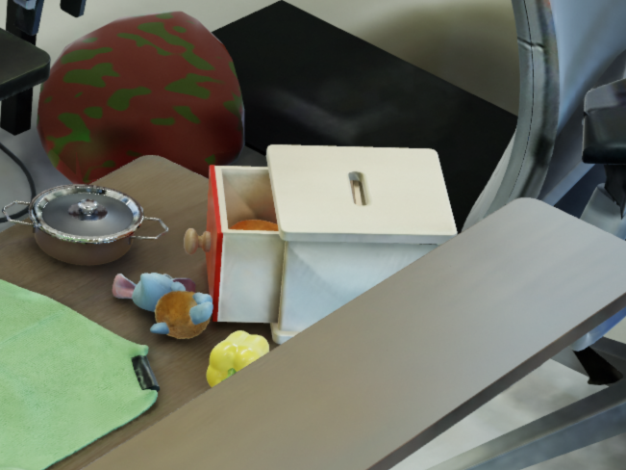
Where along the depth axis is the plush toy seen at (x=175, y=294), counting from the camera? approximately 3.01 metres
please estimate depth for pixel (x=313, y=359) approximately 2.77 metres
What's the distance to the green cloth seen at (x=12, y=360) from the camera position? approximately 2.95 metres
Say the depth of pixel (x=222, y=441). approximately 2.66 metres
What's the distance from my viewpoint to the silver pot lid seen at (x=60, y=209)? approximately 3.11 metres
Find the depth of pixel (x=588, y=304). approximately 2.88 metres
